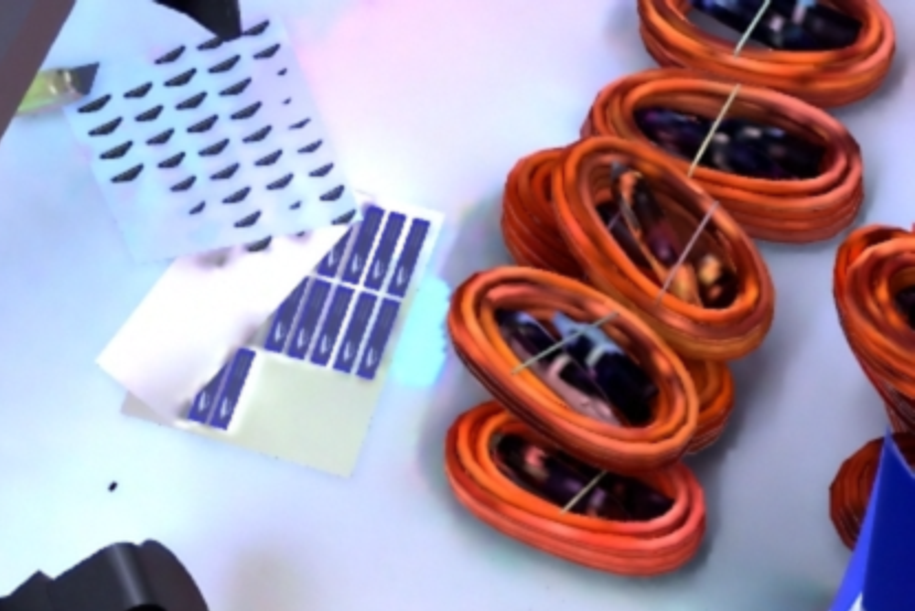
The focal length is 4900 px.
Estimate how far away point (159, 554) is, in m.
2.283
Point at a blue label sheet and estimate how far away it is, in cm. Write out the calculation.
Position in the image: (329, 336)
Opposite edges: (165, 271), (394, 353)
Size in pixels = √((394 - 165)² + (353 - 271)²) = 243 px
Real size ≈ 13.3 cm
Depth = focal length × real size / size in pixels = 4900 × 13.3 / 243 = 268.2 cm
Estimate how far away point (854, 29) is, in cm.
269.3
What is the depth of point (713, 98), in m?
2.676
